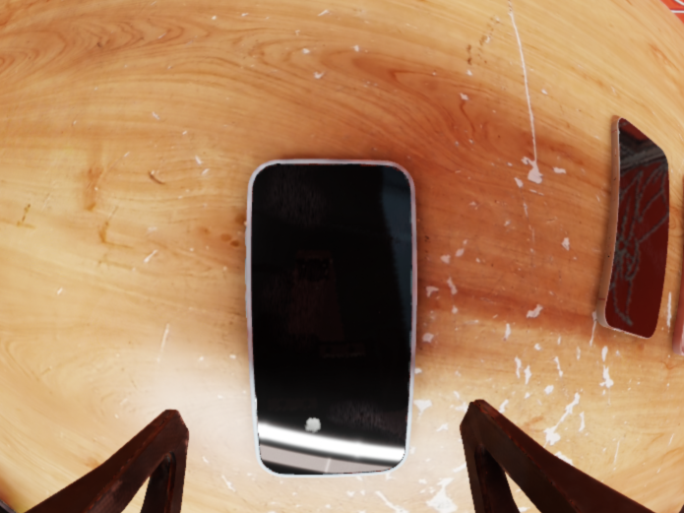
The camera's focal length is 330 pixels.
how much farther is pixel column 549, row 247 compared to pixel column 278, row 426

2.5 cm

Depth check: is pixel column 76, row 284 in front of pixel column 555, row 204 from the camera's point of view?

Yes

What's the z-distance of the black phone seen at column 309, row 280 from the camera?

14.2 cm

Camera distance of pixel column 78, row 438?

13.7 cm

Length of the straight line joining the black phone seen at column 309, row 280 and pixel column 549, row 247?

13.3 cm

Next, the distance between pixel column 555, row 204 and pixel column 76, row 284.

27.3 cm

